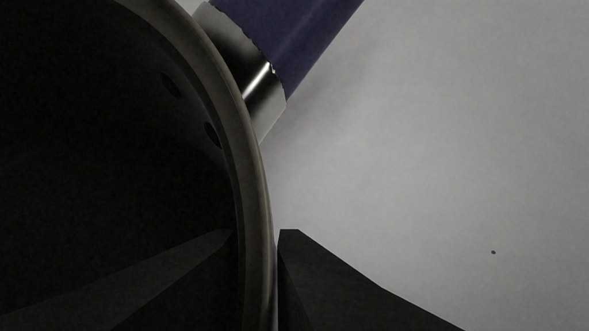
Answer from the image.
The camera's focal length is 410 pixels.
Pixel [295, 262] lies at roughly 61 millimetres from the camera.
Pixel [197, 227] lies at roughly 156 millimetres from the camera.
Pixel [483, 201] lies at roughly 222 millimetres from the camera.
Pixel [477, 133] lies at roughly 239 millimetres from the camera.
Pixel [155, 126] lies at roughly 162 millimetres from the camera.
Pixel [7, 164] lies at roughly 172 millimetres from the camera.
